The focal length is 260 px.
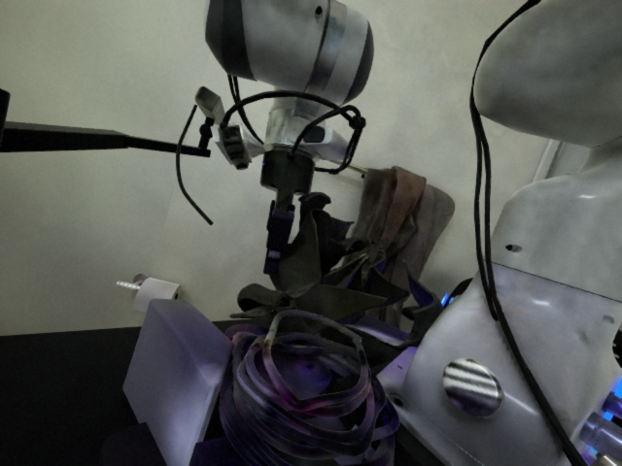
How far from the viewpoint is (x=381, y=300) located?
1.018ft

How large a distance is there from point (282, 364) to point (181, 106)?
90.8 cm

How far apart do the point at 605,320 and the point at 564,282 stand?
0.128 feet

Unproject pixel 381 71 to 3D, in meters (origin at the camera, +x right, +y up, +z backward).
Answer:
(0.254, 0.583, -0.923)

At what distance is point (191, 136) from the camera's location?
34.03 inches

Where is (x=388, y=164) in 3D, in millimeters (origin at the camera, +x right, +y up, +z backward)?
(296, 263, -982)

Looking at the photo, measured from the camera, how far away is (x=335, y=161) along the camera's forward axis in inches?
34.35

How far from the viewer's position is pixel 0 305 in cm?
86.0

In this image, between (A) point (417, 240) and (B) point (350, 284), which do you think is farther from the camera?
(A) point (417, 240)

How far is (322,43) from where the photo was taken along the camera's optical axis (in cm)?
25.5

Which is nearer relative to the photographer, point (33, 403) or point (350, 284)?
point (33, 403)

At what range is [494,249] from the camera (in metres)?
0.263

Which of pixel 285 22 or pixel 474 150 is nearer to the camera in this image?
pixel 285 22

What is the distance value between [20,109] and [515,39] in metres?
1.219

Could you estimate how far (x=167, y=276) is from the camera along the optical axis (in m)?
0.926

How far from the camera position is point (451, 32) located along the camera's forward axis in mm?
938

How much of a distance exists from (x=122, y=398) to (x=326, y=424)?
6.93 inches
